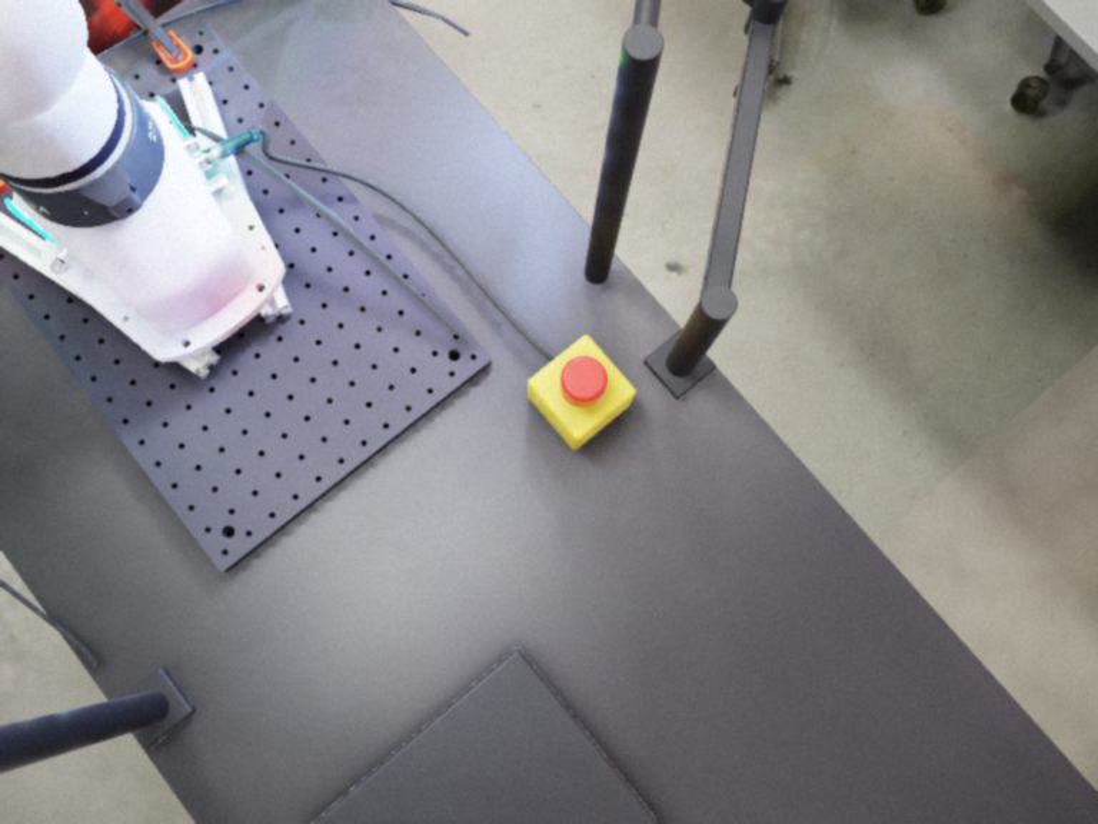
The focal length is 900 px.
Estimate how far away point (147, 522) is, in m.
0.81
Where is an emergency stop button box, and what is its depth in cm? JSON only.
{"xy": [589, 379], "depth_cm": 75.9}
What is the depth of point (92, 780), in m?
1.50
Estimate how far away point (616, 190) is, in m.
0.67
